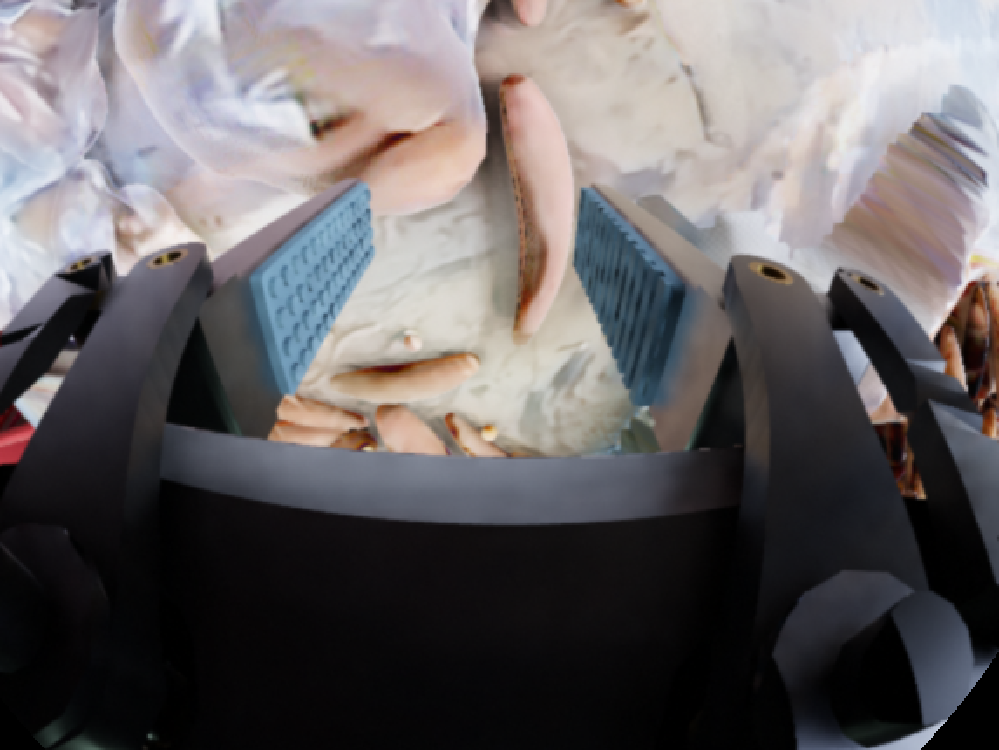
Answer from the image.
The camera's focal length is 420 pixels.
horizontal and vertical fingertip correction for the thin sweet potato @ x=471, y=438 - 8 mm to the left, 212 mm down
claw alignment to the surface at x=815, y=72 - 177 mm to the right, 71 mm up
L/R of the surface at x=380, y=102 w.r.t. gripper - Left
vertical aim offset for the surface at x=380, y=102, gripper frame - 32 mm up
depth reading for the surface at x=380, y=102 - 118 mm
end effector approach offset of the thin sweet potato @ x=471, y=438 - 124 mm
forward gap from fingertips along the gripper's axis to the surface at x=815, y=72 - 85 mm
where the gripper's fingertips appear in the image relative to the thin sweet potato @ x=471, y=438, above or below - Above
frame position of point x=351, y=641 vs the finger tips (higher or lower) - Lower
